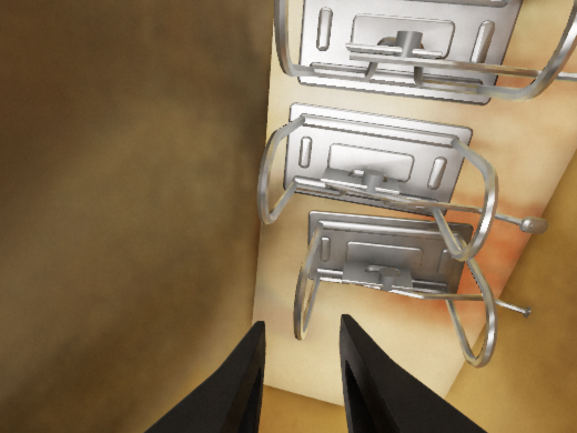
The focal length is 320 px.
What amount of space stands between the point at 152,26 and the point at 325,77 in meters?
0.076

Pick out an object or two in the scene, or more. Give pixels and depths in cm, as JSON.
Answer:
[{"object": "metal ring mechanism", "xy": [454, 19], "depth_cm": 11.8}]

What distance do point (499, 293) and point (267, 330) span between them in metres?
0.137

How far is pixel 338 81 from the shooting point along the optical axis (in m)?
0.136

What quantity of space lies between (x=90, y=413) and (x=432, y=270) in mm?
150

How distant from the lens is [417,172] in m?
0.143

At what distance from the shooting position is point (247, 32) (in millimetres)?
115

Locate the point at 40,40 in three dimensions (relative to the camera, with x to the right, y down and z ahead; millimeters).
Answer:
(-40, -28, 53)

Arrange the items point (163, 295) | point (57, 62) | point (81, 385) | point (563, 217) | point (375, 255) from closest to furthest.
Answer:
point (57, 62)
point (81, 385)
point (163, 295)
point (563, 217)
point (375, 255)

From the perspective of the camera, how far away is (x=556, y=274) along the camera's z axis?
0.399ft

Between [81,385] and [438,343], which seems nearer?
[81,385]

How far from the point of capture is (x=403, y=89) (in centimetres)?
13.1

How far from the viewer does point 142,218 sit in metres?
0.085

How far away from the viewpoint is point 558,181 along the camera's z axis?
0.430 ft

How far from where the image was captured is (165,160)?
0.289 feet

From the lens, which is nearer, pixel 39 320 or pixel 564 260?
pixel 39 320

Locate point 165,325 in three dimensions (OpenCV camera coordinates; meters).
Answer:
(-0.040, 0.036, 0.107)

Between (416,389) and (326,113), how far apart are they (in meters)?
0.115
